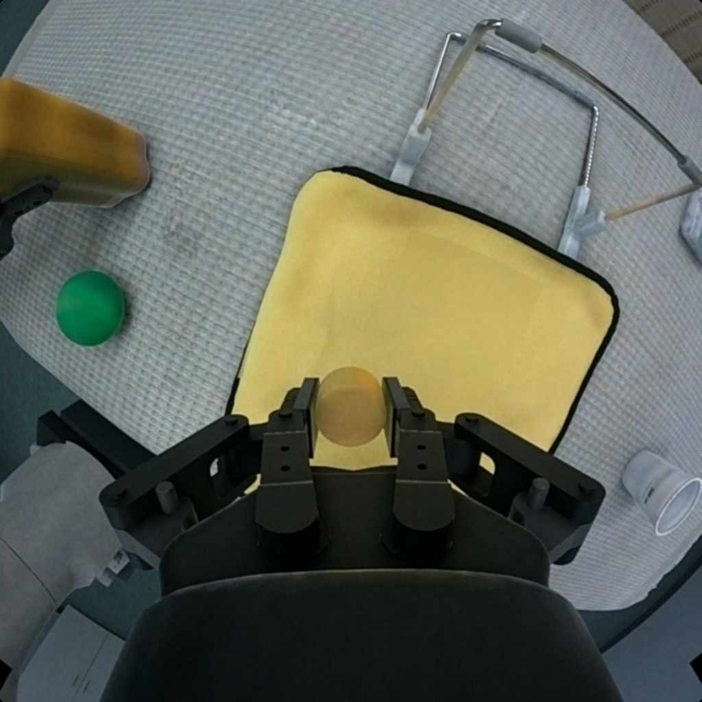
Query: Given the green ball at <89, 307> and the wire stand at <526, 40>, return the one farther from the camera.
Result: green ball
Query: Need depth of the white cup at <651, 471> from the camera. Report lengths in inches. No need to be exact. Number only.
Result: 10
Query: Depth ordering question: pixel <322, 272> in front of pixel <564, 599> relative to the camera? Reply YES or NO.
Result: NO
